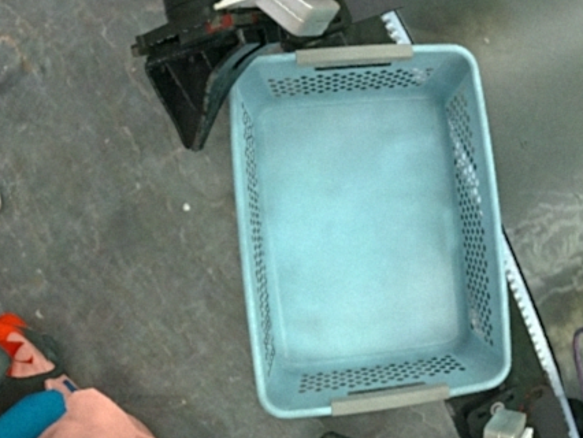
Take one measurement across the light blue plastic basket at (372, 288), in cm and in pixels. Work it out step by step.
Physical size ≈ 21.5 cm
Opposite edges: (239, 241), (499, 212)
Apparent size = √((499 − 239)² + (241 − 212)²) = 262 px
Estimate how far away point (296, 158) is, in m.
0.451
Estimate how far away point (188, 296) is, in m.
0.430
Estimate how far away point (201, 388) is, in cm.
42.1
